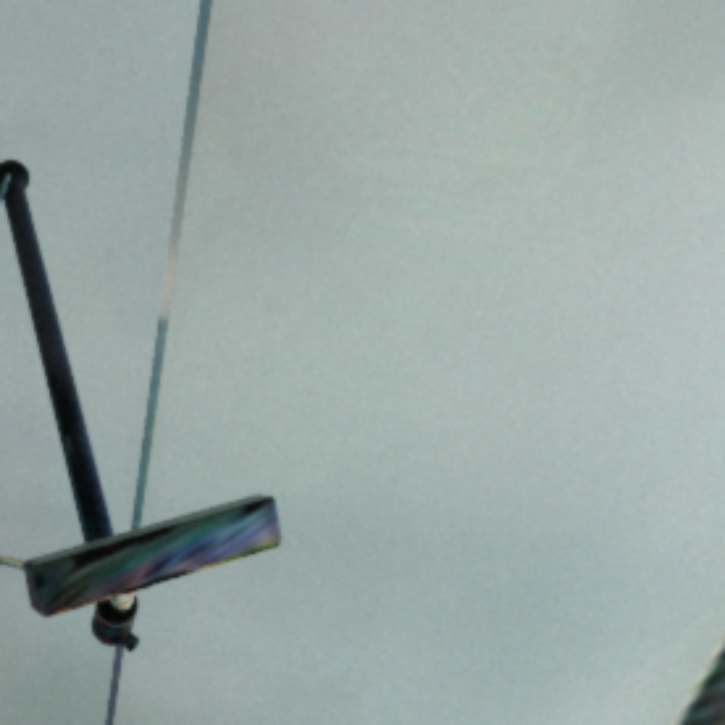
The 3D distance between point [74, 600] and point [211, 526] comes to 10.2 centimetres.
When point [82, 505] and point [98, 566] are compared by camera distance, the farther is point [82, 505].
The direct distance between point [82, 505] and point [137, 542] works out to 16.3 centimetres.
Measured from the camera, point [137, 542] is 85.2 centimetres away.
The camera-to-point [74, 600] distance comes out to 83.0 centimetres.
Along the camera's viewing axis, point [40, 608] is 82.2 centimetres out.
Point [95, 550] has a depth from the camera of 83.9 centimetres.
